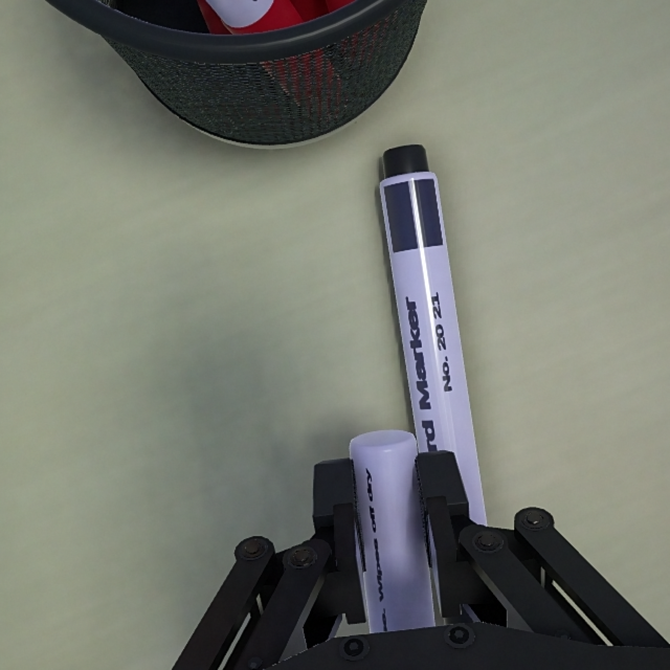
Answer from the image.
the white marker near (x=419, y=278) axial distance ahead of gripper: 5.1 cm.
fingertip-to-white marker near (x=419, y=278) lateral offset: Right 1.3 cm.
